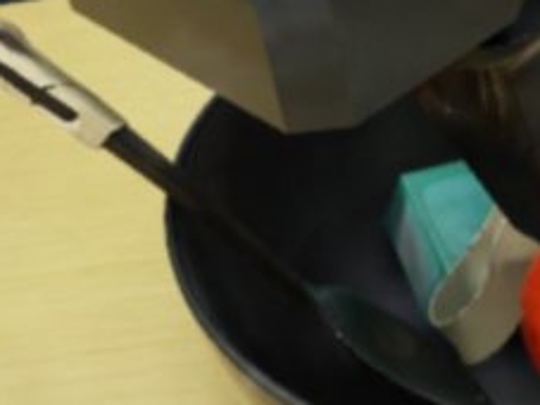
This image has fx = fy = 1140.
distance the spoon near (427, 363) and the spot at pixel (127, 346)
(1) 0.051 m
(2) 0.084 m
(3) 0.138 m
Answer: (2) 0.084 m
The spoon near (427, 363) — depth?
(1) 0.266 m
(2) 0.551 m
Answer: (1) 0.266 m
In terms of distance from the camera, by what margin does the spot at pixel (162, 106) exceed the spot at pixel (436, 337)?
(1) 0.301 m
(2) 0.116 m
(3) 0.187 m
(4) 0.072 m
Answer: (2) 0.116 m
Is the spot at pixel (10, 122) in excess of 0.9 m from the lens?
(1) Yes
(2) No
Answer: (2) No
